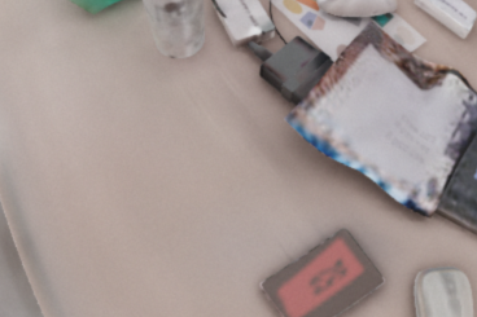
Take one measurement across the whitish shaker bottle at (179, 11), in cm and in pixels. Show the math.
Real size ≈ 7.2 cm
Endpoints: (147, 17), (203, 7)
Apparent size = √((203 − 147)² + (17 − 7)²) = 57 px
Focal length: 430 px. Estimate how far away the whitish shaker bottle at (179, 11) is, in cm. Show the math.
Distance = focal length × real size / apparent size = 430 × 7.2 / 57 = 54.3 cm
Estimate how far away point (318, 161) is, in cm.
51.8
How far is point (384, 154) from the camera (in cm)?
48.9
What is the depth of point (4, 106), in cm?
56.0
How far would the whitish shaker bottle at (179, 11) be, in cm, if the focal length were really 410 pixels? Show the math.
Distance = focal length × real size / apparent size = 410 × 7.2 / 57 = 51.8 cm
